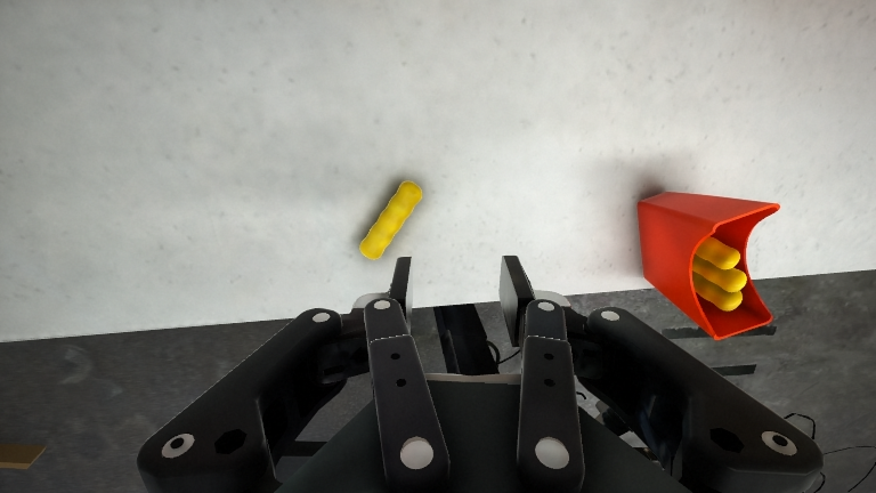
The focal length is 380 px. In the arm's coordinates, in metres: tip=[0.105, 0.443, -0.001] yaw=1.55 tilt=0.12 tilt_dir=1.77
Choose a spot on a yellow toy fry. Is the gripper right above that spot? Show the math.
Yellow toy fry: pixel (370, 244)
Spot straight below the gripper: (436, 220)
Gap right in the picture ≈ -0.042 m
Gap up in the picture ≈ -0.011 m
Picture right, in the arm's axes = (cos(yaw), sin(yaw)) = (cos(1.55), sin(1.55)) = (0.021, 1.000)
Picture up, in the arm's axes = (-sin(yaw), cos(yaw)) = (-1.000, 0.021)
Move = gap right × picture right + gap up × picture up = -0.042 × (0.021, 1.000) + (-0.011) × (-1.000, 0.021) = (0.010, -0.042) m
Goal = tip + move = (0.105, 0.443) + (0.010, -0.042) = (0.115, 0.401) m
Distance to move = √(0.010² + (-0.042)²) = 0.043 m
Lined up (within 0.02 m)? 0.043 ≥ 0.02, so no
